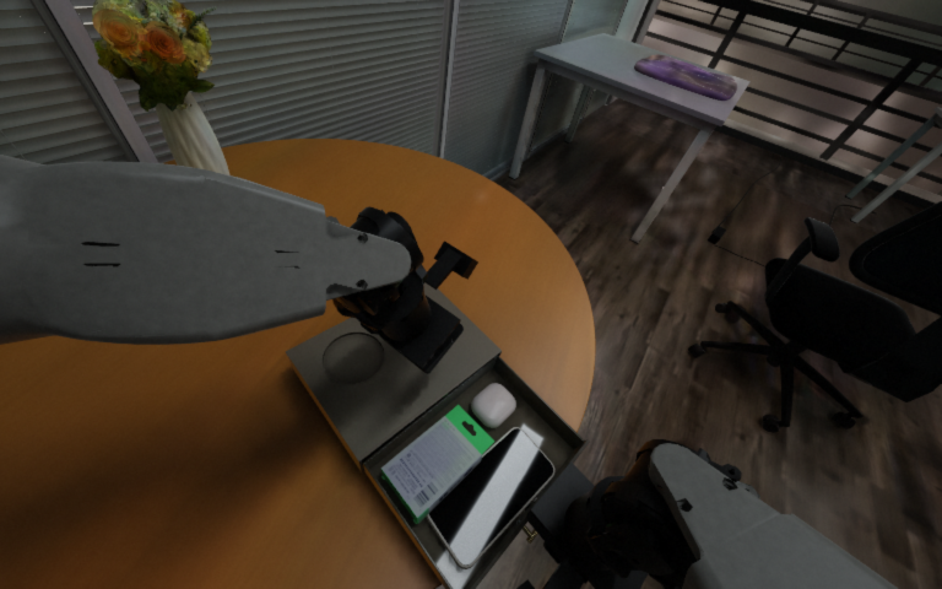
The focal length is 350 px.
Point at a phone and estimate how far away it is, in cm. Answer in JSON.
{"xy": [519, 461], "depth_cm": 45.5}
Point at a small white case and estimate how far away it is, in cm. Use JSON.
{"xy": [498, 403], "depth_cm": 49.3}
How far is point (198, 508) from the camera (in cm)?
38.4
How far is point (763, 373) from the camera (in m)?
1.610
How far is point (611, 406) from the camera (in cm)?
137.7
